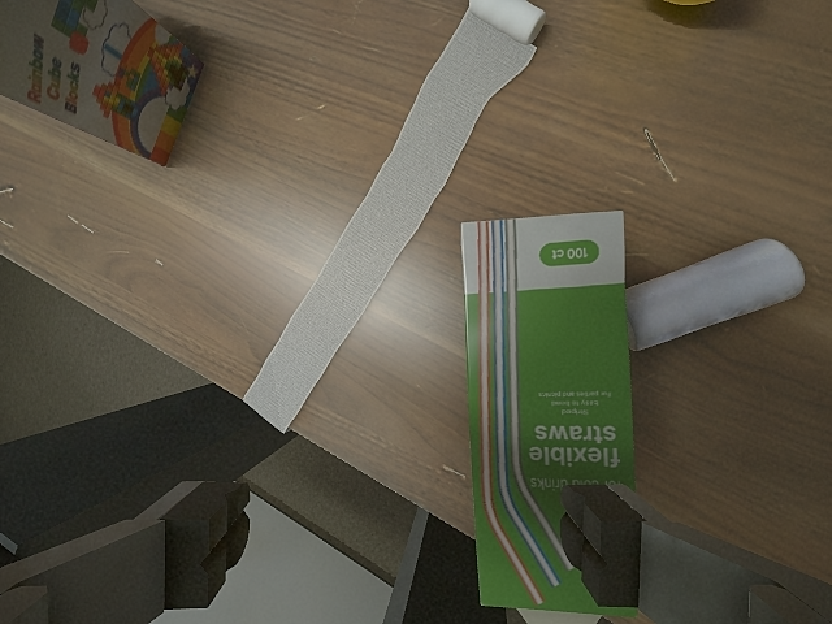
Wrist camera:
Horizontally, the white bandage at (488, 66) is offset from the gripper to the right.
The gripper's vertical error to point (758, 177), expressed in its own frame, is 13 centimeters up.
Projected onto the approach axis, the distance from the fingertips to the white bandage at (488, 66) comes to 14 centimeters.
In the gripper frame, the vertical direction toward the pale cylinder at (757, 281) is up.
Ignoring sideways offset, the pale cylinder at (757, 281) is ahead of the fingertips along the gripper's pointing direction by 8 centimeters.
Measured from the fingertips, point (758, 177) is 26 centimeters away.
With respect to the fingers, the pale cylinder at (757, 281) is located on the right.
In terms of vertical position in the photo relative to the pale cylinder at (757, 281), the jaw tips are further down.
